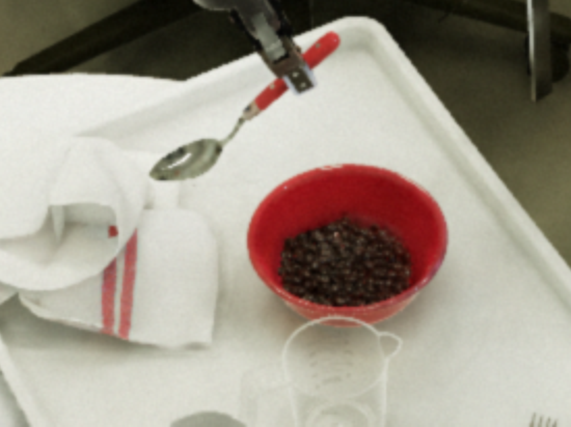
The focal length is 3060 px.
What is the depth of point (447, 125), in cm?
260.2
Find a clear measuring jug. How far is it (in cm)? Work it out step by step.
Position in the image: (320, 378)
Opposite edges: (245, 372), (385, 372)
Size in pixels = 385 − 245 = 140 px
Real size ≈ 11.4 cm
Depth = focal length × real size ÷ size in pixels = 3060 × 11.4 ÷ 140 = 249.2 cm
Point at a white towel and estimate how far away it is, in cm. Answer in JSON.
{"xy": [61, 191], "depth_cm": 248.4}
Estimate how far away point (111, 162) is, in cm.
255.2
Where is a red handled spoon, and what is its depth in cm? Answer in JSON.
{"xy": [189, 160], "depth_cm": 245.1}
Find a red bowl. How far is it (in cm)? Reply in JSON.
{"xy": [283, 220], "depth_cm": 252.0}
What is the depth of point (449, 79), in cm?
371.4
